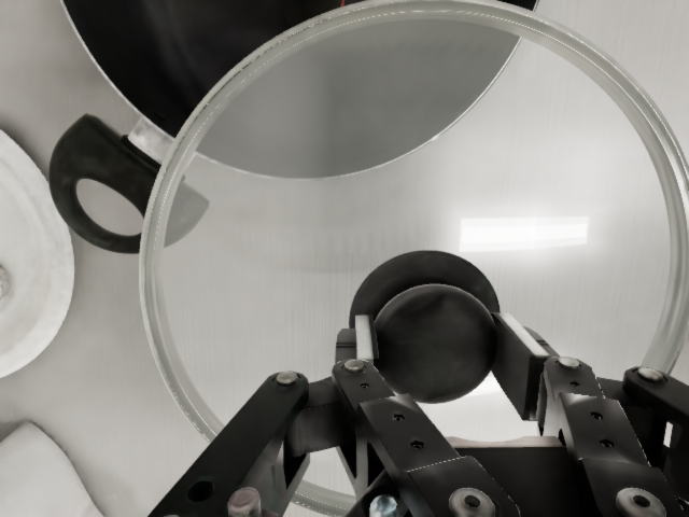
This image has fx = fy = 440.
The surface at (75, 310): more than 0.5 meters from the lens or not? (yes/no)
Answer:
No.
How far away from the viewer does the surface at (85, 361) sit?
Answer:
0.371 meters.
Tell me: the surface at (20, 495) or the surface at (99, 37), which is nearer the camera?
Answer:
The surface at (99, 37).
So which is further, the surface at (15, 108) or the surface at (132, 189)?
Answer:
The surface at (15, 108).
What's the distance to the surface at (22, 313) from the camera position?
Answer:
0.354 meters.
